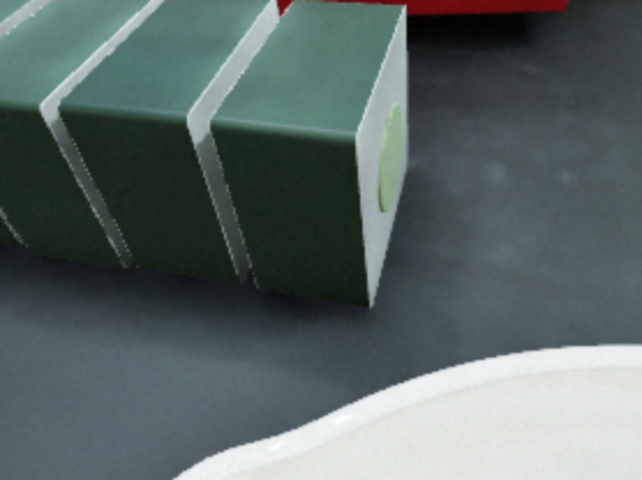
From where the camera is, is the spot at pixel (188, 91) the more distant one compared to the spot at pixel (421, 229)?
no
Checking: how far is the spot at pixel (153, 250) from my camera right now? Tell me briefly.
Somewhere near 0.100 m.
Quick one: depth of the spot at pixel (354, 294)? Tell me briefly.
0.093 m or so.
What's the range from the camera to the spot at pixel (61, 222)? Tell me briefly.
0.100 m, roughly.
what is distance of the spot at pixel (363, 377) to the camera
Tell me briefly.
0.090 m, roughly.
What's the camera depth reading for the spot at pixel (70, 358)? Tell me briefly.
Its depth is about 0.098 m.
